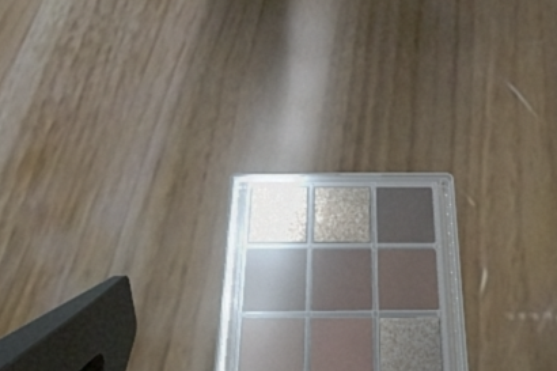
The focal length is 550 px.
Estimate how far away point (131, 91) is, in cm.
18.9
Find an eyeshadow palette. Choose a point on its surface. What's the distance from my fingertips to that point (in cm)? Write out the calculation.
Where the fingertips would meet: at (352, 298), depth: about 11.3 cm
Eyeshadow palette: at (319, 294), depth: about 15.4 cm
Ahead = object depth - fingertip depth = 15.4 - 11.3 = 4.1 cm
Right of the fingertips: about -1.0 cm
Down from the fingertips: about 1.3 cm
Straight-line distance = sqrt(ahead^2 + right^2 + down^2) = sqrt(4.1^2 + (-1.0)^2 + 1.3^2) = 4.4 cm
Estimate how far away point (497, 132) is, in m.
0.187
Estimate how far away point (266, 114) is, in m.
0.187
